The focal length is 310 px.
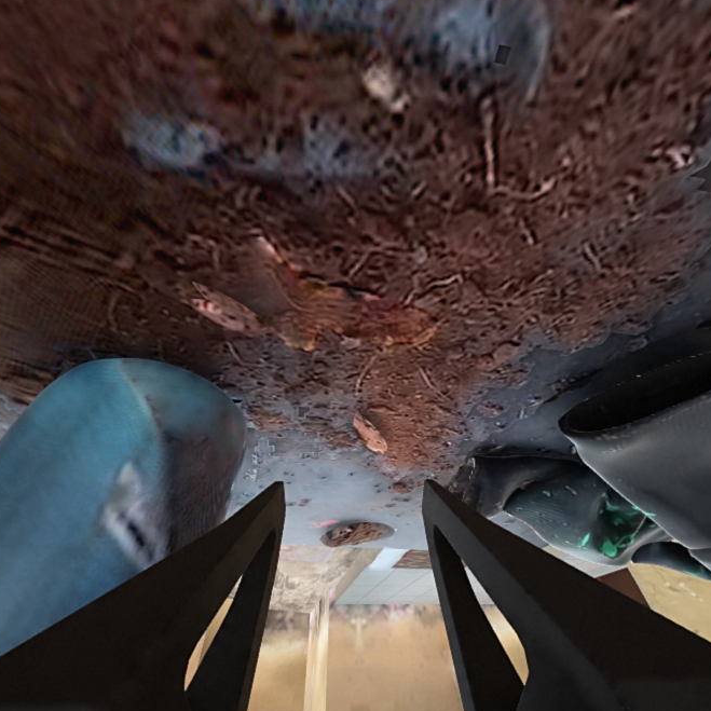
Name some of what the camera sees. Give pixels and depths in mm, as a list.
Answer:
- dry leaf [365, 432]: 170 mm
- glove [684, 446]: 138 mm

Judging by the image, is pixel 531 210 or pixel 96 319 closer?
pixel 531 210

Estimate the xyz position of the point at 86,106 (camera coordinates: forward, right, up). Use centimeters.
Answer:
(8.2, -6.6, 6.0)

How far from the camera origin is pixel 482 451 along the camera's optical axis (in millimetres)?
193

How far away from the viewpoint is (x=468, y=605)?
0.08 m

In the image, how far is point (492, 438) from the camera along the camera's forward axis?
186 mm

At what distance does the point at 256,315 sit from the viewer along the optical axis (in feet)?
0.39

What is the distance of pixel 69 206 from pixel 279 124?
0.07m

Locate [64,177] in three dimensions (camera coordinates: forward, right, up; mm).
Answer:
(92, -81, 49)

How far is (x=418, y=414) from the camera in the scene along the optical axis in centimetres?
16.6

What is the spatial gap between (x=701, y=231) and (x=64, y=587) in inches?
8.57

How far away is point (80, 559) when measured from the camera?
8.2 centimetres

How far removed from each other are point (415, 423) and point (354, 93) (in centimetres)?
14.2

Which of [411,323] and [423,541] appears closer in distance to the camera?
[411,323]

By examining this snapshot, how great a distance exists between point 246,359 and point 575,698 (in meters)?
0.13

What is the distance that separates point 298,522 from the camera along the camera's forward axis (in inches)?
10.59

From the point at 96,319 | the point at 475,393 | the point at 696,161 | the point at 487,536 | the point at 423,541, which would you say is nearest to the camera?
the point at 487,536

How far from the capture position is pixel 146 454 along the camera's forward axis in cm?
10.5
